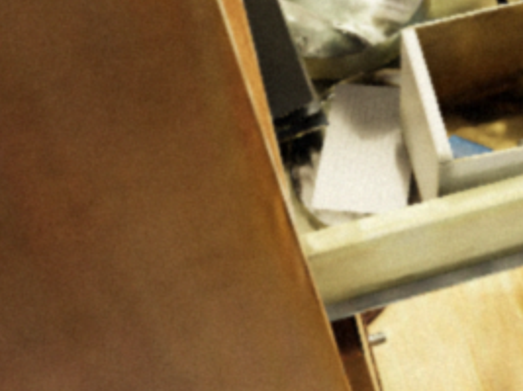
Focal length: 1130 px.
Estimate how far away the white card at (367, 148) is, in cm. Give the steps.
True size ~ 4.9 cm
Edges: (323, 143), (407, 154)
Apparent size = sqrt((407 - 323)**2 + (154 - 143)**2) = 85 px
Depth = focal length * true size / apparent size = 1130 * 4.9 / 85 = 65.1 cm
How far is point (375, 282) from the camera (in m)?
0.599
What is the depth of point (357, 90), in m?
0.679
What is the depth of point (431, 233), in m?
0.569
